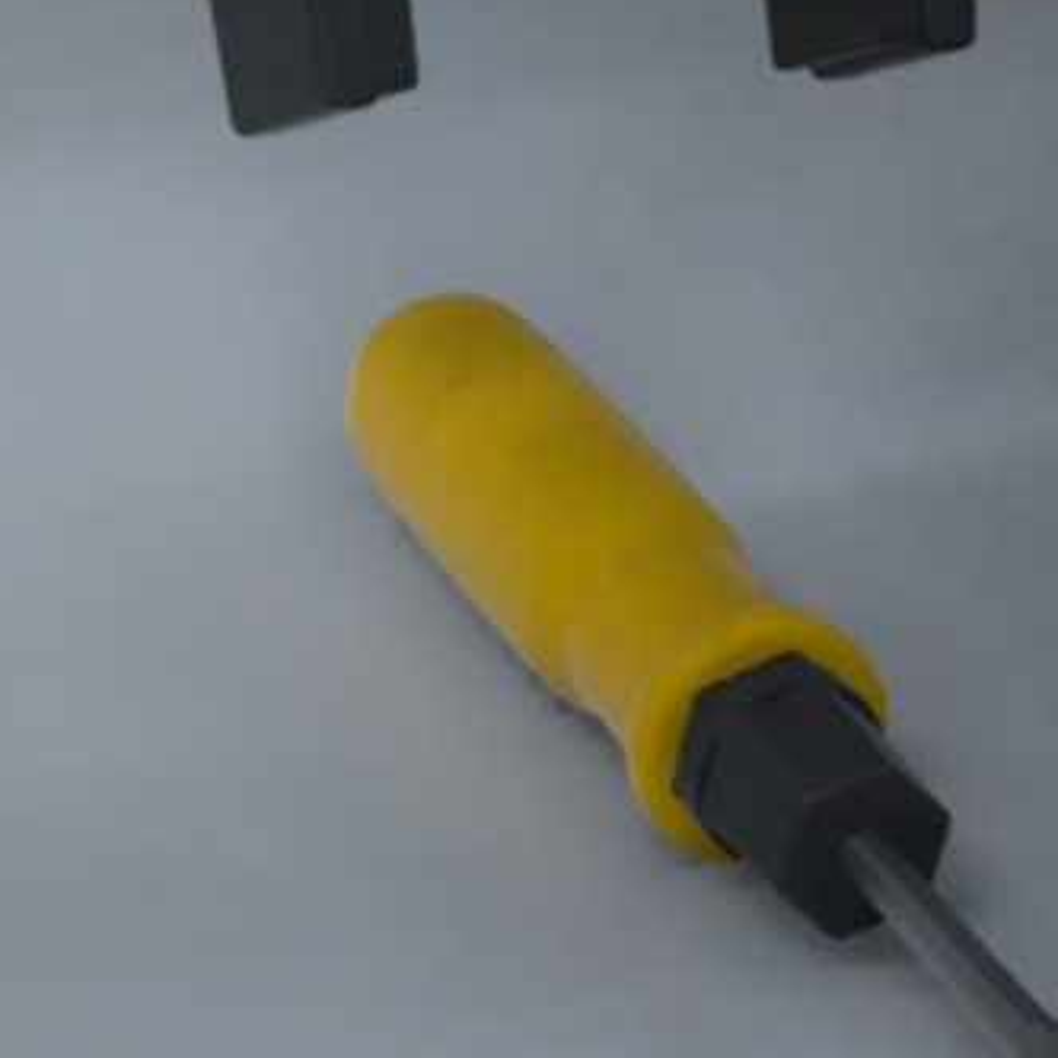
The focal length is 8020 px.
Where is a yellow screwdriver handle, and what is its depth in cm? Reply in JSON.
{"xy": [482, 444], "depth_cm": 59.8}
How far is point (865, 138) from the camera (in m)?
0.693
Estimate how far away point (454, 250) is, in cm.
67.4
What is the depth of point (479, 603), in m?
0.596
